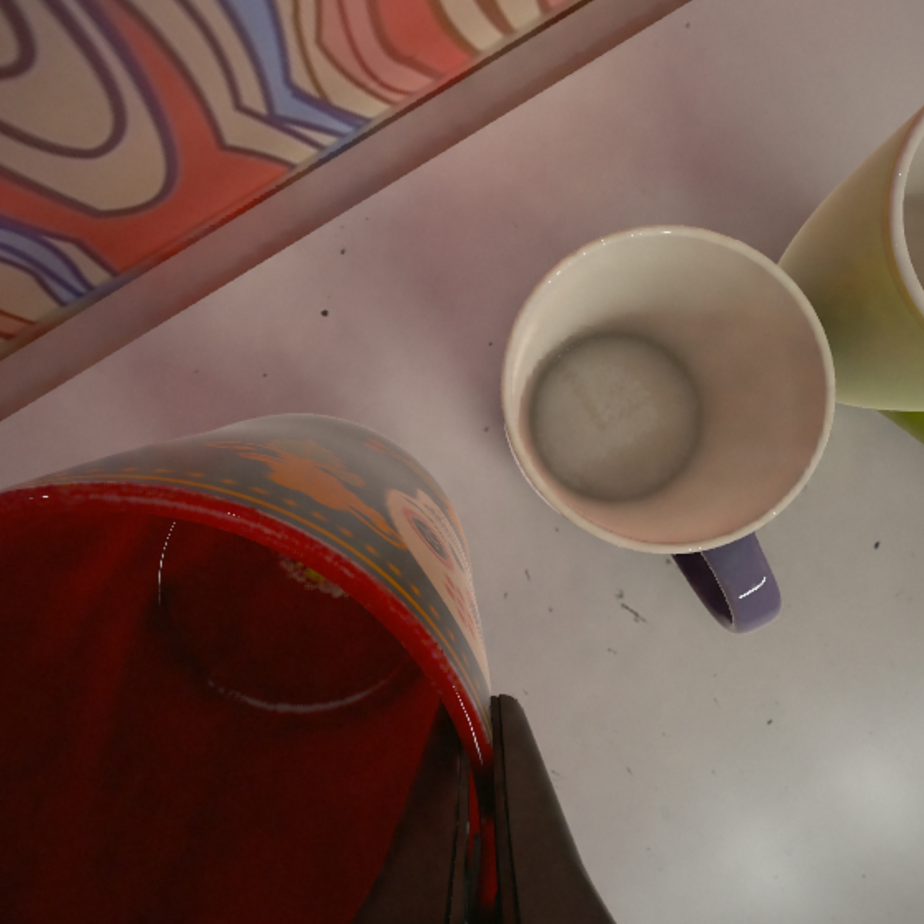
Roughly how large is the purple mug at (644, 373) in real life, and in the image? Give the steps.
Real size ≈ 8.6 cm
Edge pixels: (530, 293), (804, 484)
Size in pixels = √((804 − 530)² + (484 − 293)²) = 334 px
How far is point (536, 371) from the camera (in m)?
0.230
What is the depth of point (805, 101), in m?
0.242
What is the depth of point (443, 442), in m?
0.244
